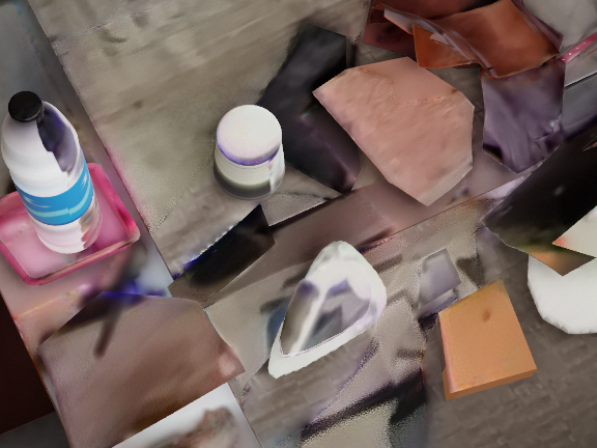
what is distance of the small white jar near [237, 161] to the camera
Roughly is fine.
In this image, the depth of the small white jar near [237, 161] is roughly 1.5 metres.
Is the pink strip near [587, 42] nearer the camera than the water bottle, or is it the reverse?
In the comparison between the pink strip near [587, 42] and the water bottle, the closer to the camera is the water bottle.
